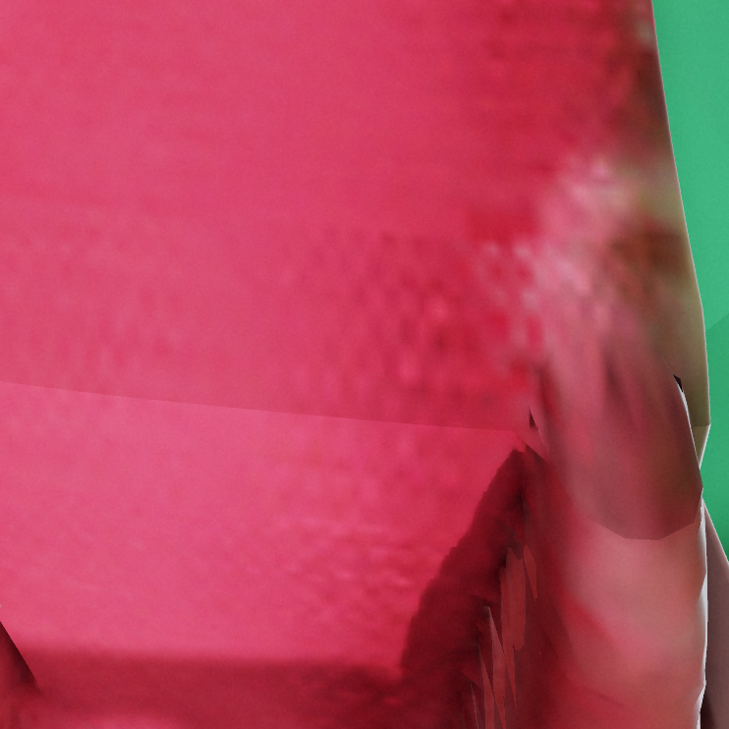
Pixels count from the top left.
* **the surface at (x=459, y=306) to the surface at (x=317, y=376) dist:** 9 millimetres.
* **distance camera to the surface at (x=180, y=649):** 95 millimetres.
* **the surface at (x=459, y=306) camera distance:** 80 millimetres.
* **the surface at (x=317, y=376) z-depth:** 80 millimetres.
* **the surface at (x=607, y=236) distance from the surface at (x=598, y=583):** 20 millimetres.
* **the surface at (x=11, y=592) distance from viewpoint:** 95 millimetres.
